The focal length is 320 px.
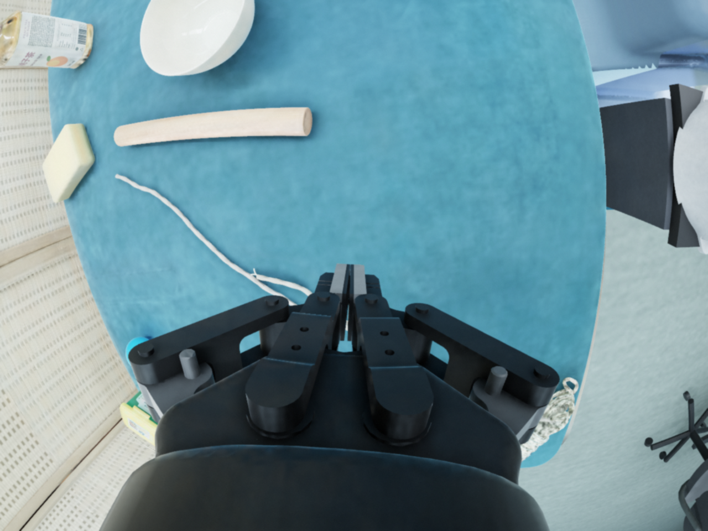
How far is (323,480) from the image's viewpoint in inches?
0.96

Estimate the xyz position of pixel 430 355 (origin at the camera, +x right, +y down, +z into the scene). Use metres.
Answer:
(0.029, 0.035, 0.117)

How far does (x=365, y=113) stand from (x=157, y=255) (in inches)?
11.60

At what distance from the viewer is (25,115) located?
0.41 metres

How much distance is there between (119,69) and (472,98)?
1.341 feet

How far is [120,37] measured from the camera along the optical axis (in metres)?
0.25

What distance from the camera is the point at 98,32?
253 mm

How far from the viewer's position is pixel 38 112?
442 millimetres

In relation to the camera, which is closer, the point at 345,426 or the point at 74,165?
the point at 345,426

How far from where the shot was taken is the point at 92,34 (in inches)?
9.91

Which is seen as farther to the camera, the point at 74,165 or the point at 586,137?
the point at 74,165

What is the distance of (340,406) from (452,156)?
0.24 metres

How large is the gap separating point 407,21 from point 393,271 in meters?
0.23

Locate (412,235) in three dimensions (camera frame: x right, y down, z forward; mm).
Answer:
(53, -26, 282)

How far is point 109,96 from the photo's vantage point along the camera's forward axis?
0.28 meters

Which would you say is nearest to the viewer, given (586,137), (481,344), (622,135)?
(481,344)

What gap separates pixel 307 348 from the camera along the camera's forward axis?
78 mm
